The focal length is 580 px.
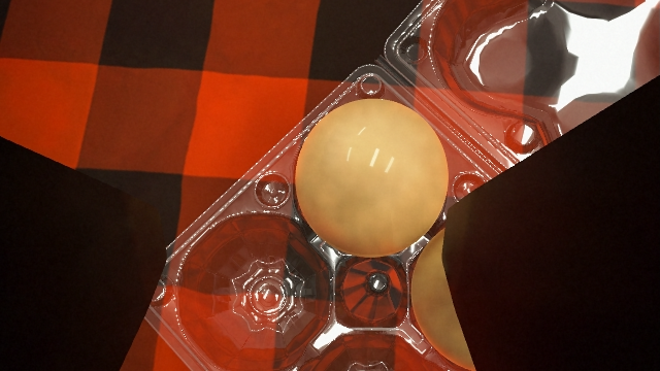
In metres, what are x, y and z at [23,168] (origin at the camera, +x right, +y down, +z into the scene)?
(-0.032, -0.002, 0.061)

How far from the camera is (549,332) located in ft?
0.200

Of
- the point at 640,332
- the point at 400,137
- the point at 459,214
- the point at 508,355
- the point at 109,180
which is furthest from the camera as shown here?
the point at 109,180

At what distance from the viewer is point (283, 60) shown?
221 mm

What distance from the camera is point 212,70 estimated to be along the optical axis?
8.69 inches

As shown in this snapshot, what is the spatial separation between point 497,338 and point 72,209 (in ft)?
0.188

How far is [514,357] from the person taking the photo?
0.072 meters

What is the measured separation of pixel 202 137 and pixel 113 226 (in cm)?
13.3

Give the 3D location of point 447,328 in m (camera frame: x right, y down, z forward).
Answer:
(0.030, 0.036, 0.147)

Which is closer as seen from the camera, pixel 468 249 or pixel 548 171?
pixel 548 171

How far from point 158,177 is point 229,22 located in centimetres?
6.7

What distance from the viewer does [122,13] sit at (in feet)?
0.745

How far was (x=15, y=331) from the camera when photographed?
0.199 ft

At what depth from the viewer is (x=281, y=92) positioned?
218mm

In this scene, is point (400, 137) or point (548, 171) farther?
point (400, 137)

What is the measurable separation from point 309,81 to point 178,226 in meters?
0.072

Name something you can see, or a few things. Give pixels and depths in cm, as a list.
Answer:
- egg (381, 145): 14.1 cm

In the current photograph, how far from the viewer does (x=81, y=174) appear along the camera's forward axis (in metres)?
0.074
